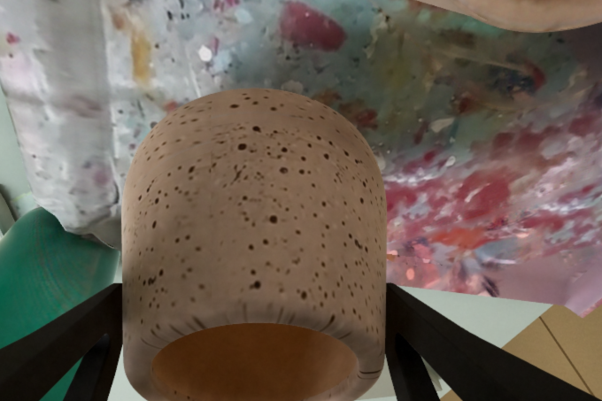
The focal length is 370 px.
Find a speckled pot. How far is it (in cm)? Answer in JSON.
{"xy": [210, 264], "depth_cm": 8.2}
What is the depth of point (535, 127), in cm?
20.6
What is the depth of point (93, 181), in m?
0.20
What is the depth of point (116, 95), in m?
0.18
